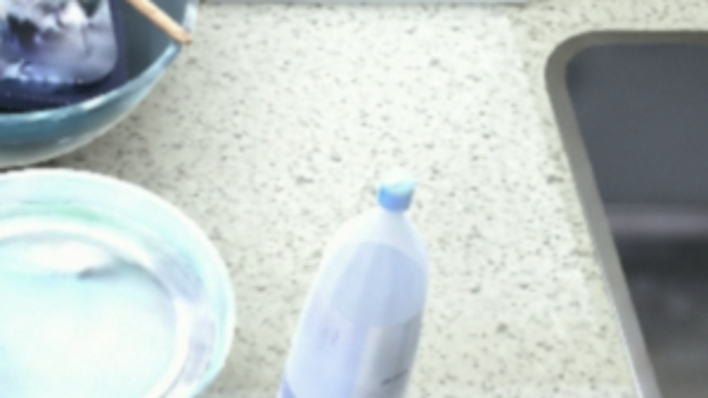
estimated depth of the spot at (451, 58) (metres): 1.7
lens-to-spot at (619, 17) distance (metres): 1.7
the spot at (417, 380) vs the spot at (486, 41) nearer: spot at (417, 380)
